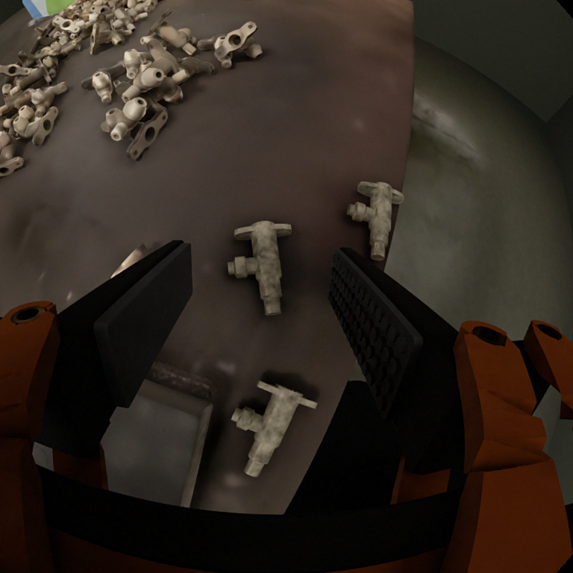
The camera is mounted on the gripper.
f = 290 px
The up/down move of the end effector in its own frame that lines it up with the valve fitting at 261,236 is 0.003 metres up.
The camera sees the pipe fitting at 42,103 at a depth of 0.190 metres.
Measured along the approach axis, the fingertips are short of the valve fitting at 261,236 by 0.048 metres.
The left/right displacement of the pipe fitting at 42,103 relative to the tool tip is 0.214 metres to the left.
To center on the point at 91,77, the arm must translate left.
